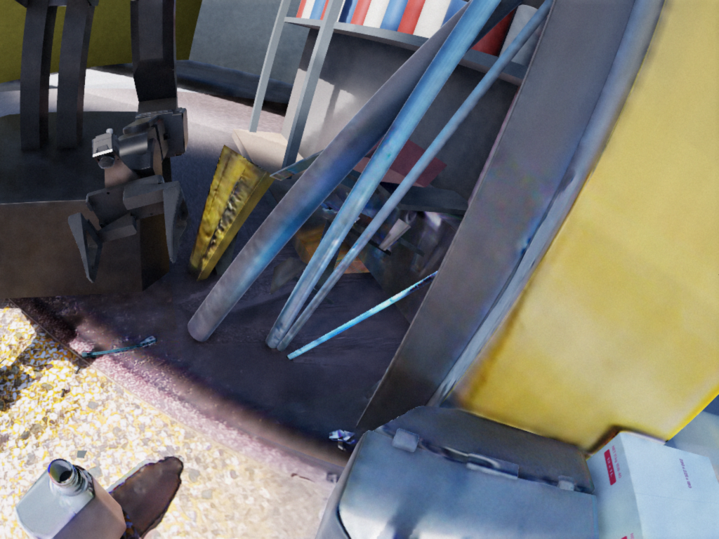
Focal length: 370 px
The extra depth of the grey pipe at (347,143) over the point at (187,215) is 0.06 metres.
The point at (368,480) appears at a camera distance of 0.35 metres.
From the lens, the point at (26,372) is about 0.45 metres away.
The vector from the grey pipe at (347,143) to the yellow tapered panel at (220,229) has a length of 0.43 metres.
The blue-grey pipe at (480,88) lies at roughly 0.44 metres from the camera.
From the lens, the yellow tapered panel at (220,229) is about 0.78 metres away.
